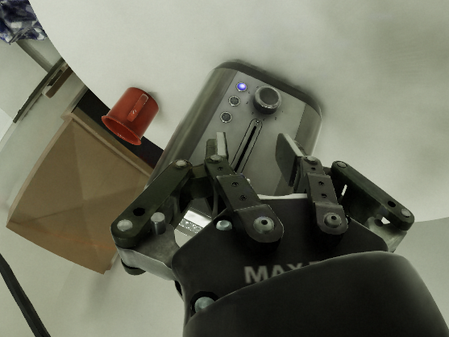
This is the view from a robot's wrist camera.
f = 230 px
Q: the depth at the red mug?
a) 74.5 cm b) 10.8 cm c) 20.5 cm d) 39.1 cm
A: d
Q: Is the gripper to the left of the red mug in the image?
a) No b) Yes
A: a
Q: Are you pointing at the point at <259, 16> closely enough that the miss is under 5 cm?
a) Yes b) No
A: b
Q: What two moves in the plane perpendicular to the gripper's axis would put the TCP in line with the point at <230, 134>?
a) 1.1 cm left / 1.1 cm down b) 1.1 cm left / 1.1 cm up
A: a
